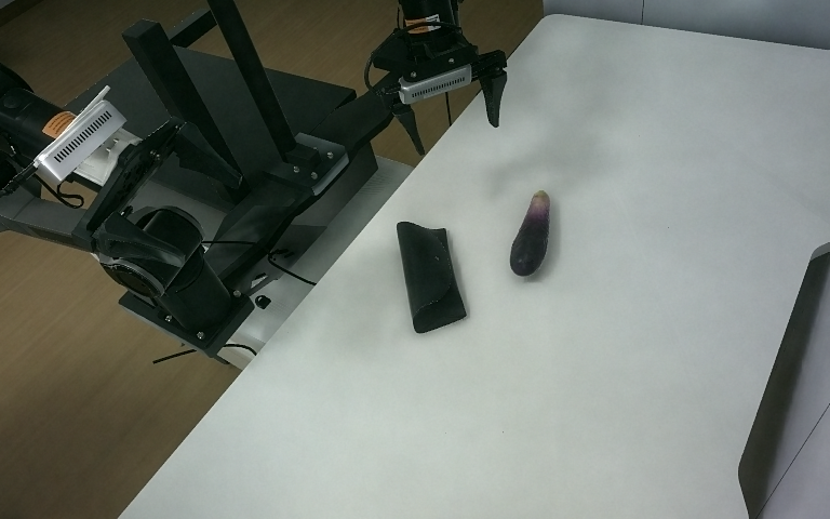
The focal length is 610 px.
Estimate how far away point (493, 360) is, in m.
0.749
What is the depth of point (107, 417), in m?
1.726
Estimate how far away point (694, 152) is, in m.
0.905
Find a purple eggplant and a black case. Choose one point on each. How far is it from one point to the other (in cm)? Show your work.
Purple eggplant: pixel (530, 240), depth ≈ 79.8 cm
Black case: pixel (423, 283), depth ≈ 79.5 cm
Gap in the image plane ≈ 15.2 cm
Depth gap = 79.8 − 79.5 = 0.3 cm
Total distance = √(gap in the image plane² + depth gap²) = √(15.2² + 0.3²) = 15.2 cm
